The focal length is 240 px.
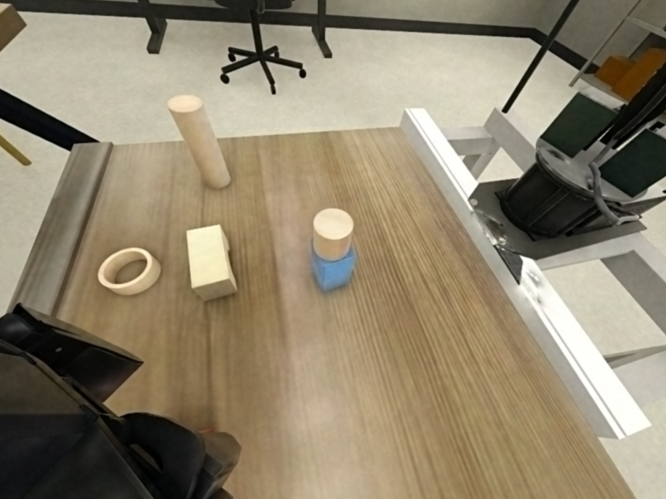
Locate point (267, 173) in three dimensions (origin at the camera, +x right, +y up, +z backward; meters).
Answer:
(-0.082, 0.096, -0.321)

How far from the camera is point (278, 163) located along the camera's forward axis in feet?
1.094

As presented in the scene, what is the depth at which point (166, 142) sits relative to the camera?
341 mm

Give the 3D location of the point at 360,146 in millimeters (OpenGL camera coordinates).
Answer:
(42, 154, -369)

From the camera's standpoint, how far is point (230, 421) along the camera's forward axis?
0.173 metres

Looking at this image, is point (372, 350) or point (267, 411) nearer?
point (267, 411)

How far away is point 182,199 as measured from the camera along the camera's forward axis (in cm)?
28.8

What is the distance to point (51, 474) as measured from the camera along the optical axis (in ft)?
0.166

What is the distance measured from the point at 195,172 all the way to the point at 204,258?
0.502ft

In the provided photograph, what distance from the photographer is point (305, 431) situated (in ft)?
0.563

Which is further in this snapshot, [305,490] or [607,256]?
[607,256]

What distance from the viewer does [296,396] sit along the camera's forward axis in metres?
0.183

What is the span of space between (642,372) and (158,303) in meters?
0.519

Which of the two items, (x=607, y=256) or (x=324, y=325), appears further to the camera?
(x=607, y=256)

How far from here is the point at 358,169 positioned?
1.111 feet

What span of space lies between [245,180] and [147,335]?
0.194 m

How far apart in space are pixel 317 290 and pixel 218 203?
0.157 m
